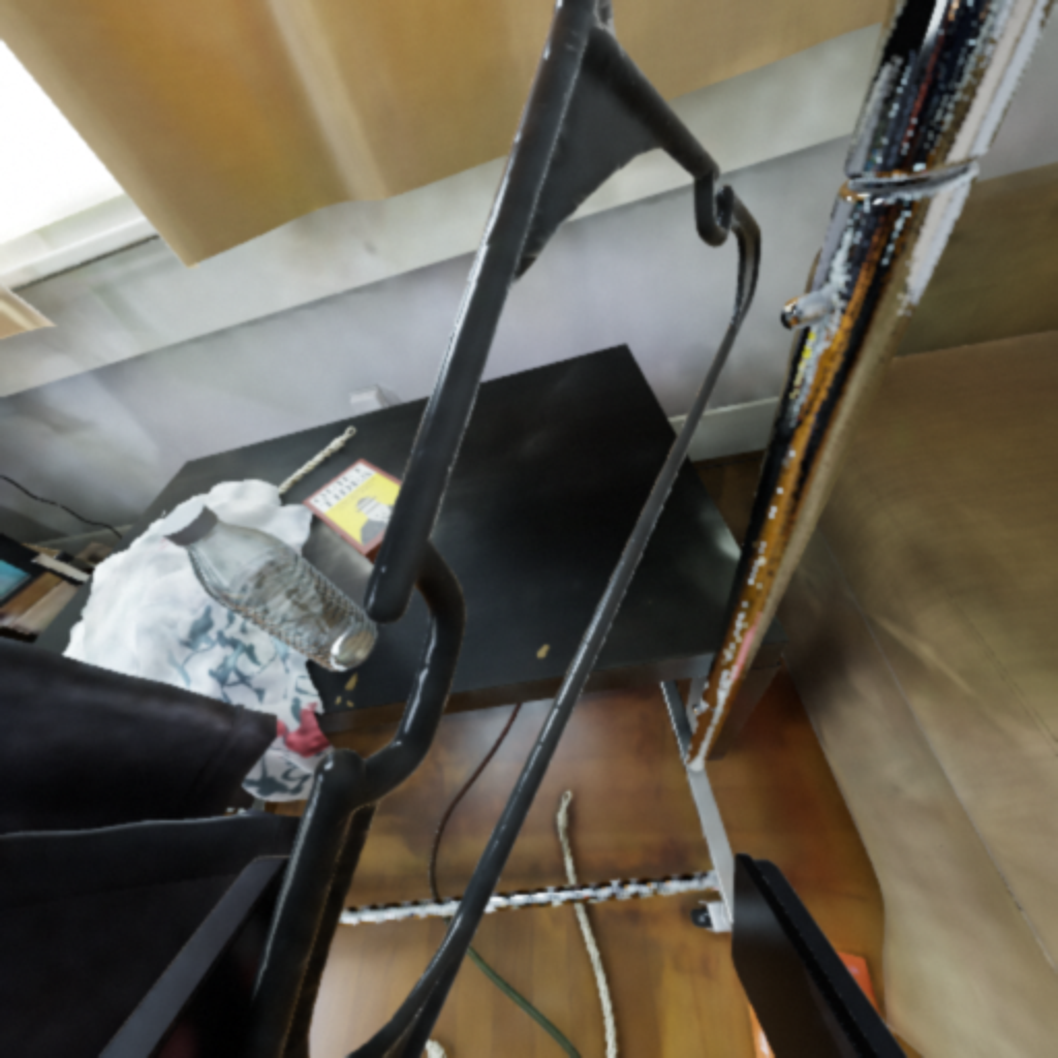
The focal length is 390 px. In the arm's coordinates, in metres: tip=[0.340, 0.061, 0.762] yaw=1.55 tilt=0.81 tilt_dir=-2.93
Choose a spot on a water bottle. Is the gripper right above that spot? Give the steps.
Water bottle: pixel (251, 554)
Where the gripper would land: (635, 866)
Error right in the image ≈ -0.212 m
Error up in the image ≈ 0.164 m
Image right, in the arm's axes = (cos(yaw), sin(yaw)) = (cos(1.55), sin(1.55)) = (0.021, 1.000)
Image up, in the arm's axes = (-sin(yaw), cos(yaw)) = (-1.000, 0.021)
Move = error right · image right + error up · image up = -0.212 · (0.021, 1.000) + 0.164 · (-1.000, 0.021) = (-0.168, -0.209) m
Target = tip + move = (0.340, 0.061) + (-0.168, -0.209) = (0.172, -0.148) m
Distance to move = √((-0.168)² + (-0.209)²) = 0.268 m
Lined up (within 0.02 m)? 0.268 ≥ 0.02, so no
